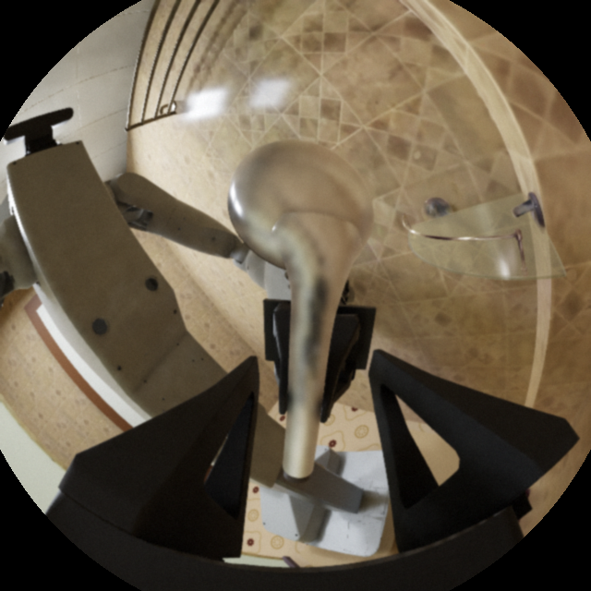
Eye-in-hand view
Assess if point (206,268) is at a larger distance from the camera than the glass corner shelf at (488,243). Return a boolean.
True
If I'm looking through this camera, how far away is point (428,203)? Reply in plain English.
Somewhere near 38.6 cm.
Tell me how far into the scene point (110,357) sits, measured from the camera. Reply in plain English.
I'd say 24.8 cm.
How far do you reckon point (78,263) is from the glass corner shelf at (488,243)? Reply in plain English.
Around 59.0 cm.
